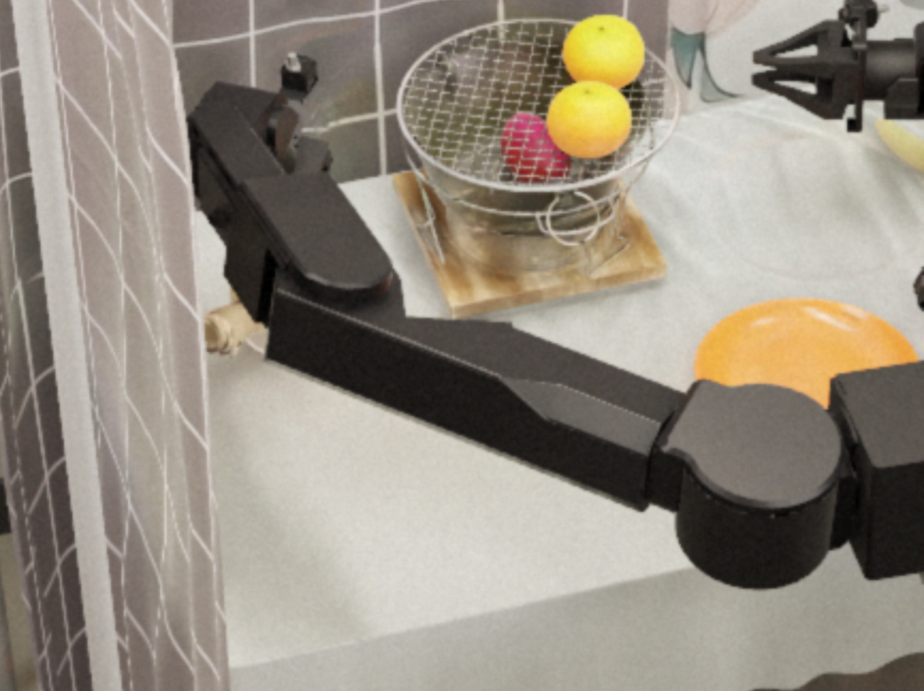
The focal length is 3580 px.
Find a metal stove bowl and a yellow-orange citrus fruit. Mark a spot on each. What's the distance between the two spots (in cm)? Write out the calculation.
Metal stove bowl: pixel (498, 220), depth: about 328.1 cm
Yellow-orange citrus fruit: pixel (587, 52), depth: about 327.2 cm
Offset in the image plane: about 17.4 cm
Depth offset = 328.1 - 327.2 = 0.9 cm
Total distance = sqrt(offset in the image plane^2 + depth offset^2) = sqrt(17.4^2 + 0.9^2) = 17.4 cm
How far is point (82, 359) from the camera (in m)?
2.522
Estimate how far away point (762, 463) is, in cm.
265.5
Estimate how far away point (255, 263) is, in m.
2.864
